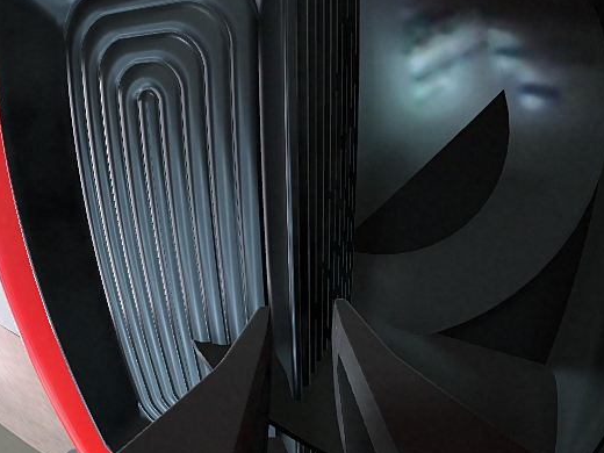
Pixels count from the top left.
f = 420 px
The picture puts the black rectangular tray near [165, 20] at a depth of 10 centimeters.
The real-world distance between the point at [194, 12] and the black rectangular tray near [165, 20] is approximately 1 centimeter.
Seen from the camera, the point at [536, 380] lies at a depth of 14 centimeters.
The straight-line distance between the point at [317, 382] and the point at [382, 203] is 8 centimeters.
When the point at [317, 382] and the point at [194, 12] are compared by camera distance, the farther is the point at [317, 382].
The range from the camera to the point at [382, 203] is 17 centimeters.
